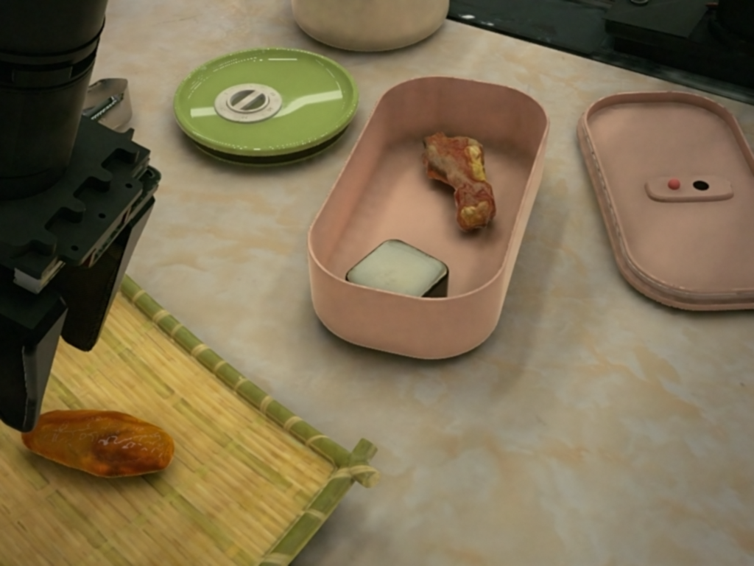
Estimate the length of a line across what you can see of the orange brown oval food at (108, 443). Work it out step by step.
Real size ~ 6.9 cm
Opposite edges: (21, 437), (174, 448)
Size in pixels = sqrt((174 - 21)**2 + (448 - 437)**2) = 153 px
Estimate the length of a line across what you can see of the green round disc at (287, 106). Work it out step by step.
Real size ~ 11.5 cm
Opposite edges: (173, 106), (357, 106)
Size in pixels = 357 - 173 = 184 px
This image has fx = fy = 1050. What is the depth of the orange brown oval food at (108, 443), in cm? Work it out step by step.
Depth = focal length * real size / size in pixels = 1050 * 6.9 / 153 = 47.4 cm
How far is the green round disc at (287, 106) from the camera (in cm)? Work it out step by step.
Depth = focal length * real size / size in pixels = 1050 * 11.5 / 184 = 65.6 cm
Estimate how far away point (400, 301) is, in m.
0.49
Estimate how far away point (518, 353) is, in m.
0.53
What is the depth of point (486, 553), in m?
0.44
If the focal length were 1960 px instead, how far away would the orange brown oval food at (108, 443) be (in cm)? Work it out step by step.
Depth = focal length * real size / size in pixels = 1960 * 6.9 / 153 = 88.4 cm
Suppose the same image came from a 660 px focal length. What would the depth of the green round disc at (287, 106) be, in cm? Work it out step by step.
Depth = focal length * real size / size in pixels = 660 * 11.5 / 184 = 41.2 cm
